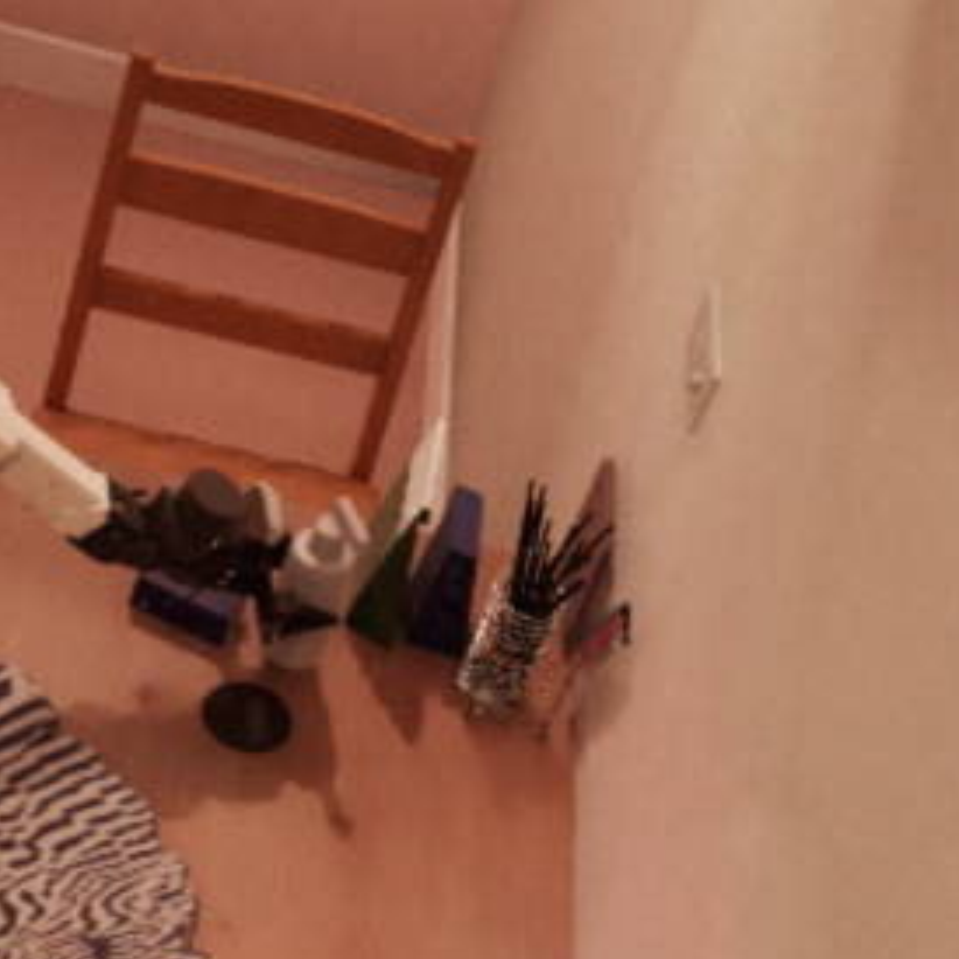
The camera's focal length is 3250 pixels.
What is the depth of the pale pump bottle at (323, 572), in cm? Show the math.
Real span ≈ 6.6 cm
Opposite edges: (287, 558), (349, 582)
Apparent span = √((349 − 287)² + (582 − 558)²) = 66 px
Distance = focal length × real span ÷ apparent span = 3250 × 6.6 ÷ 66 = 325.0 cm
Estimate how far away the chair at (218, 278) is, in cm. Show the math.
Real span ≈ 40.5 cm
Opposite edges: (81, 241), (415, 333)
Apparent span = √((415 − 81)² + (333 − 241)²) = 346 px
Distance = focal length × real span ÷ apparent span = 3250 × 40.5 ÷ 346 = 380.4 cm
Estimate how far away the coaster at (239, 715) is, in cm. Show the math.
Real span ≈ 8.9 cm
Opposite edges: (203, 717), (290, 717)
Apparent span = 290 − 203 = 87 px
Distance = focal length × real span ÷ apparent span = 3250 × 8.9 ÷ 87 = 332.5 cm
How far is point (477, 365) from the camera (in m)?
4.54
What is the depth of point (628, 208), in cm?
378.9
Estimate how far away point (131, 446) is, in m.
3.93
